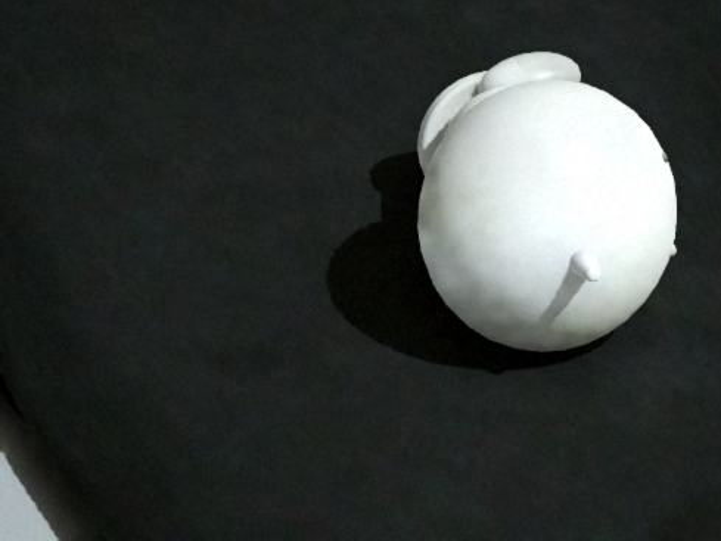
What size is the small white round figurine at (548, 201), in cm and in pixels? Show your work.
Actual size ≈ 4.6 cm
Opposite edges: (418, 201), (676, 201)
Size in pixels = 676 − 418 = 258 px
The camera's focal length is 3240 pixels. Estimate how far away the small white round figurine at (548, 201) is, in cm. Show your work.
Distance from the camera = focal length × actual size ÷ size in pixels = 3240 × 4.6 ÷ 258 = 57.8 cm
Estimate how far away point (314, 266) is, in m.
0.606
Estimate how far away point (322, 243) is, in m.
0.611
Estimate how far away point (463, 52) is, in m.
0.664
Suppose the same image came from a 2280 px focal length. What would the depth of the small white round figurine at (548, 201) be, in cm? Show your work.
Distance from the camera = focal length × actual size ÷ size in pixels = 2280 × 4.6 ÷ 258 = 40.7 cm
